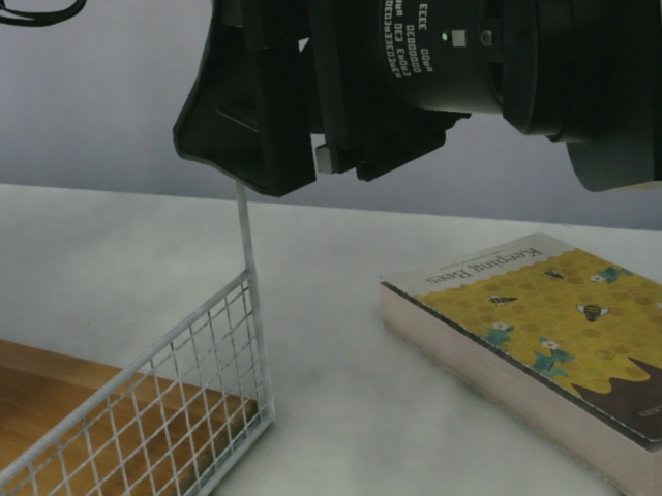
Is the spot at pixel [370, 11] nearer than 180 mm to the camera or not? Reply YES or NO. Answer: NO
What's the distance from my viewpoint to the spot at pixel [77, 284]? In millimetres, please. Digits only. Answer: 580
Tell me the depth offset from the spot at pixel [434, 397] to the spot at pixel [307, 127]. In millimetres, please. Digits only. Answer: -137
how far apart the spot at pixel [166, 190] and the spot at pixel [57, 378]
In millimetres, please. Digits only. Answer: 354
